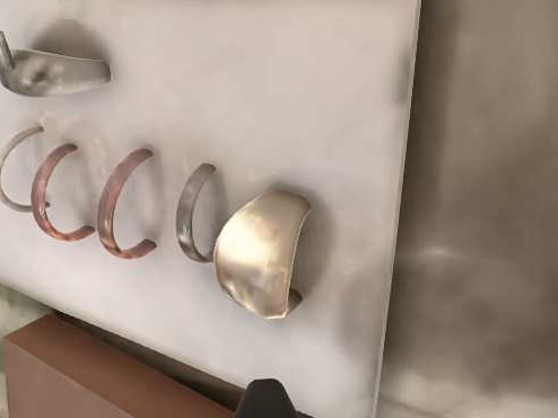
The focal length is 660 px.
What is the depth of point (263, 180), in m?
0.112
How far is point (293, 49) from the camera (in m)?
0.101
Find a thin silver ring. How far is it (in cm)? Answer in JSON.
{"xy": [0, 159], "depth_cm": 13.4}
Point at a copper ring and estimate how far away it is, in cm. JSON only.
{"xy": [46, 165], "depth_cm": 13.1}
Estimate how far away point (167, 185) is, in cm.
12.5
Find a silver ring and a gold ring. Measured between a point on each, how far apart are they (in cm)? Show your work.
Silver ring: pixel (15, 76), depth ~ 11.6 cm
Gold ring: pixel (255, 240), depth ~ 10.3 cm
Difference across the image ~ 5.0 cm
Depth difference = 11.6 - 10.3 = 1.3 cm
Straight-line distance = sqrt(difference across the image**2 + depth difference**2) = sqrt(5.0**2 + 1.3**2) = 5.2 cm
